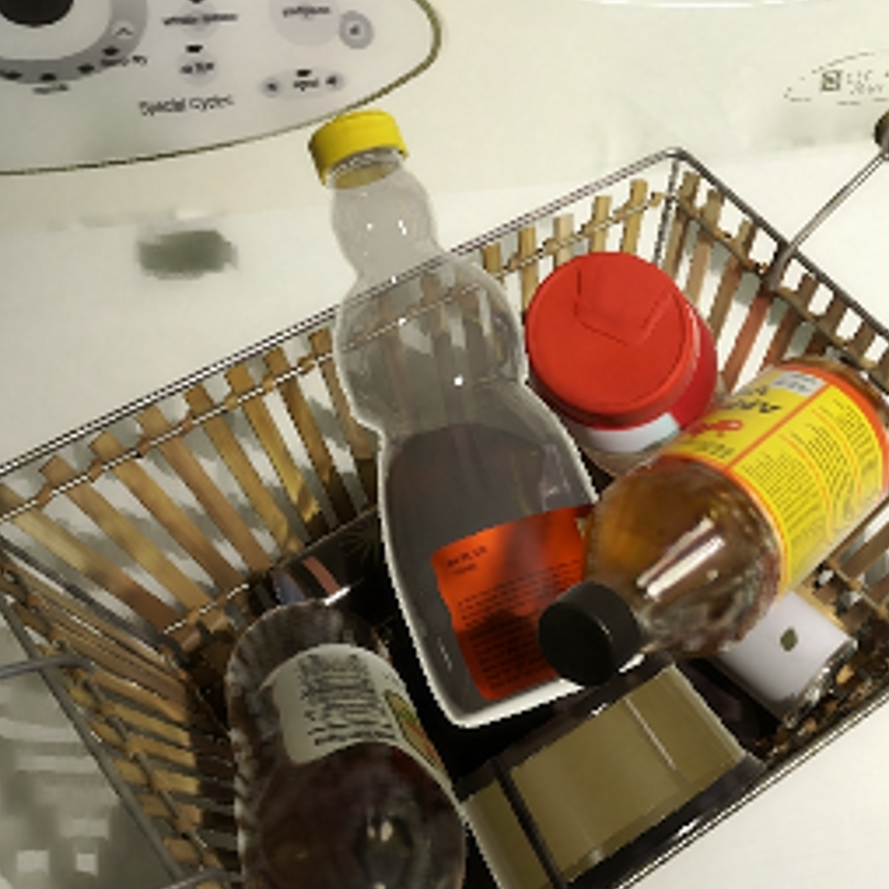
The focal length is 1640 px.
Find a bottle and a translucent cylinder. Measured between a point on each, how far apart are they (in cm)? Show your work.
Bottle: at (705, 565), depth ≈ 53.0 cm
Translucent cylinder: at (544, 859), depth ≈ 48.5 cm
Difference across the image ≈ 9.7 cm
Depth difference = 53.0 − 48.5 = 4.5 cm
Distance = √(difference across the image² + depth difference²) = √(9.7² + 4.5²) = 10.7 cm
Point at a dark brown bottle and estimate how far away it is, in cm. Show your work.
Location: (369, 820)
Edges: (234, 812), (433, 750)
Span in the image = √((433 − 234)² + (812 − 750)²) = 208 px
True span ≈ 6.3 cm
Depth = focal length × true span ÷ span in the image = 1640 × 6.3 ÷ 208 = 49.7 cm
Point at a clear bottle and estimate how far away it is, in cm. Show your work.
Location: (484, 449)
Edges: (390, 147), (538, 702)
Span in the image = √((538 − 390)² + (702 − 147)²) = 574 px
True span ≈ 21.7 cm
Depth = focal length × true span ÷ span in the image = 1640 × 21.7 ÷ 574 = 62.0 cm
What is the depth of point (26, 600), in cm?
55.0
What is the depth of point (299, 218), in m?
0.80
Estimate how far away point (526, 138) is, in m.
0.82
